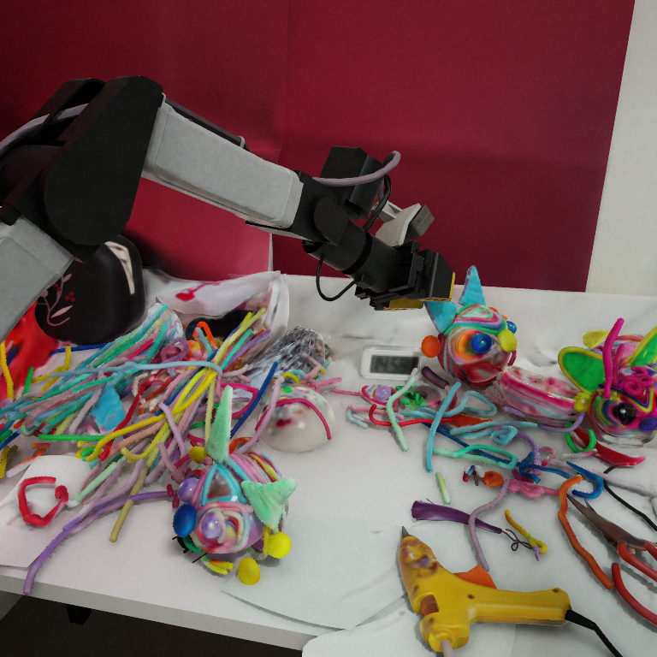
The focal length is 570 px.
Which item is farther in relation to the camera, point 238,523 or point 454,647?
point 238,523

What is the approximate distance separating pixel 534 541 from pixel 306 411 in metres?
0.27

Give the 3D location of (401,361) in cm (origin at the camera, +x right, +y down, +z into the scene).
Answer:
(10.1, 4.5, 79.2)

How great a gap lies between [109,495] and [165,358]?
10.65 inches

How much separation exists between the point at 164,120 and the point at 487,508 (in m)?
0.43

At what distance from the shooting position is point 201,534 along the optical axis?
0.45 metres

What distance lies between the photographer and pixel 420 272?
67.2 centimetres

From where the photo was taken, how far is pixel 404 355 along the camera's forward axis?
791 millimetres

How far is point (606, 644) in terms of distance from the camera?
0.39 m

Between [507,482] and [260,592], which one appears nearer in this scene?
[260,592]

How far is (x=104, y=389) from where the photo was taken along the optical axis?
649 millimetres

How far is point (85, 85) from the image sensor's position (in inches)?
17.44

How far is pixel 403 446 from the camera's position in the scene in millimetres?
631

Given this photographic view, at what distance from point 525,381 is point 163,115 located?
0.55 meters

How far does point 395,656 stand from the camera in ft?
1.30

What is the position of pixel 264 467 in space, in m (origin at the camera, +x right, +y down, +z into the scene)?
(-0.053, 0.115, 0.475)

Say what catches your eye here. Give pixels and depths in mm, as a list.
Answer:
- multicoloured ball craft (230, 500): 452 mm
- yellow hot glue gun (441, 592): 422 mm
- pink bowl (532, 393): 662 mm

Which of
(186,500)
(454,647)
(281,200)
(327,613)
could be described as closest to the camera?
(454,647)
